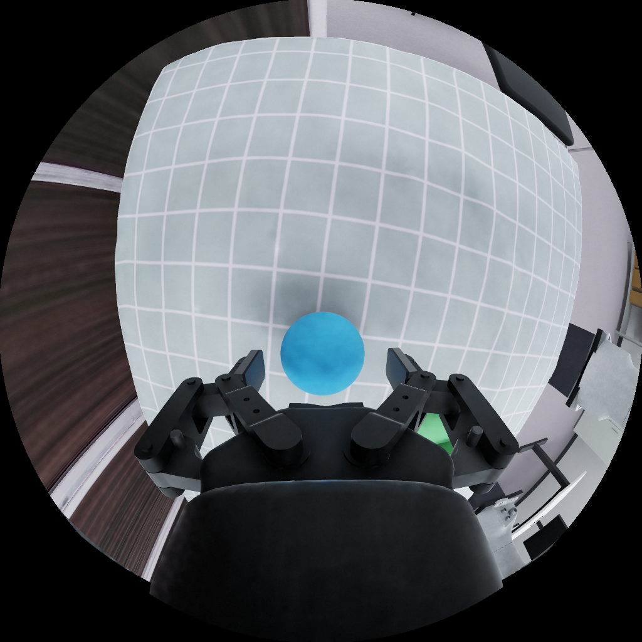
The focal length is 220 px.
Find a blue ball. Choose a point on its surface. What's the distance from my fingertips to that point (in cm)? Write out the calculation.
Where the fingertips would meet: at (325, 358), depth ≈ 15.4 cm
Blue ball: at (321, 361), depth ≈ 13.0 cm
Forward = object depth - fingertip depth = 13.0 - 15.4 = -2.4 cm
Right of the fingertips ≈ -0.3 cm
Down from the fingertips ≈ -0.3 cm
Straight-line distance = √(forward² + right² + down²) = √((-2.4)² + (-0.3)² + (-0.3)²) = 2.4 cm
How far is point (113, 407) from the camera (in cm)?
27.4
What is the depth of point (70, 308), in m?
0.202
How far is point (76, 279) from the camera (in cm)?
21.3
